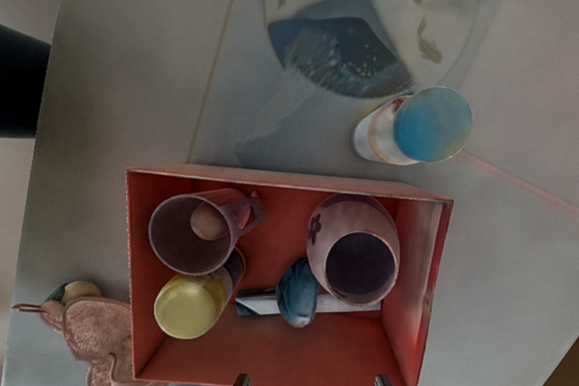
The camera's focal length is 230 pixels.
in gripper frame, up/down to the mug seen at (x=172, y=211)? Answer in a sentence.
In the wrist view, the vertical jog that puts the tool tip in line with the mug seen at (x=172, y=211) is 11.8 cm up.
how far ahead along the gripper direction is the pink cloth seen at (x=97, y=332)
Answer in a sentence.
The axial distance from the jaws to the pink cloth seen at (x=97, y=332) is 13.9 cm.
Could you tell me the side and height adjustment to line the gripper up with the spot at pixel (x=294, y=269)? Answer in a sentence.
To aim the arm at the spot at pixel (x=294, y=269), jog it 2.1 cm left and 5.0 cm up.
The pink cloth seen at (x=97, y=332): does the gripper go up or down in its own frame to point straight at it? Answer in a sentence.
In the gripper frame, pointing straight at the pink cloth seen at (x=97, y=332) requires the gripper to move down.
